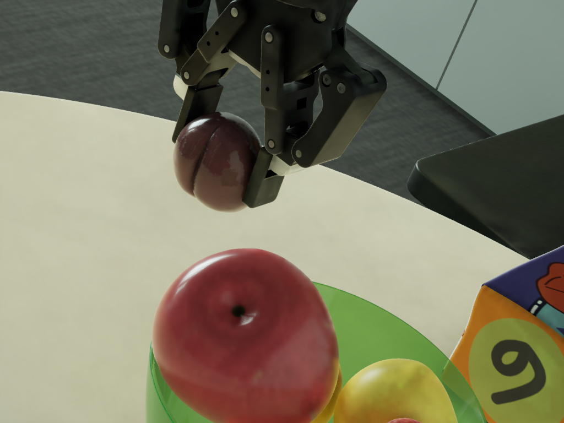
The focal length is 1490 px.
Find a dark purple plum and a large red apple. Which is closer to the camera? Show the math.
Dark purple plum: at (206, 174), depth ≈ 79.4 cm
Large red apple: at (236, 334), depth ≈ 58.5 cm
Depths: 58.5 < 79.4
Closer to the camera: large red apple
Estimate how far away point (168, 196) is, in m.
0.87
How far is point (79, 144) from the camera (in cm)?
88.6
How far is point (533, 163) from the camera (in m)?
1.20
